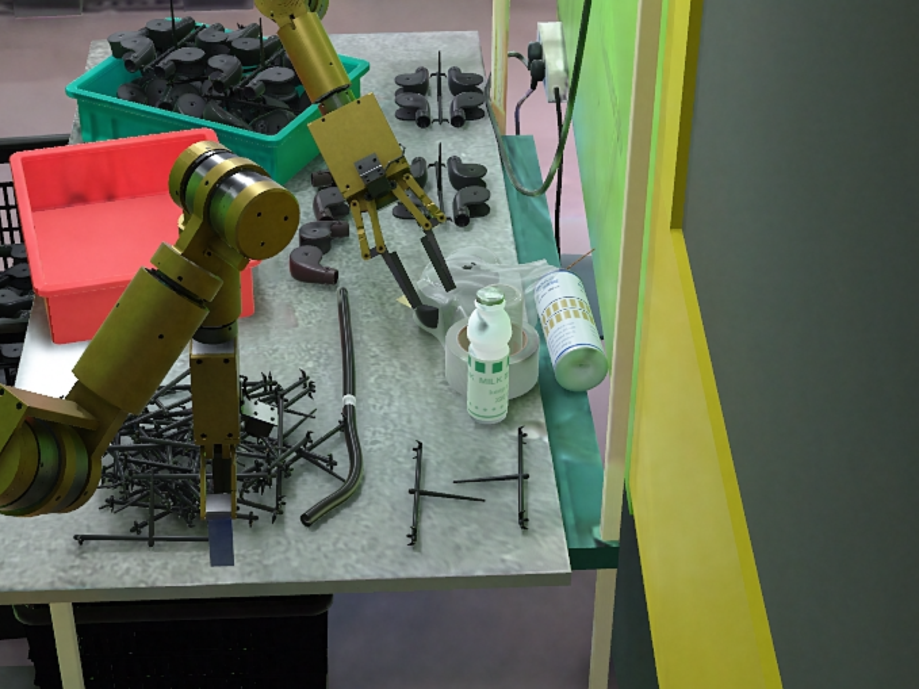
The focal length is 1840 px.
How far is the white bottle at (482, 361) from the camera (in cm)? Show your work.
Real span ≈ 4.3 cm
Edge pixels: (468, 361), (508, 361)
Span in the image = 508 - 468 = 40 px
Depth = focal length · real span / span in the image = 1840 · 4.3 / 40 = 197.8 cm
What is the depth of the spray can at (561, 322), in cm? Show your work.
Real span ≈ 6.2 cm
Edge pixels: (541, 324), (594, 319)
Span in the image = √((594 - 541)² + (324 - 319)²) = 53 px
Depth = focal length · real span / span in the image = 1840 · 6.2 / 53 = 215.2 cm
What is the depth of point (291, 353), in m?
2.134
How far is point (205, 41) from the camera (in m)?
2.532
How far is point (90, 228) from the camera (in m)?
2.359
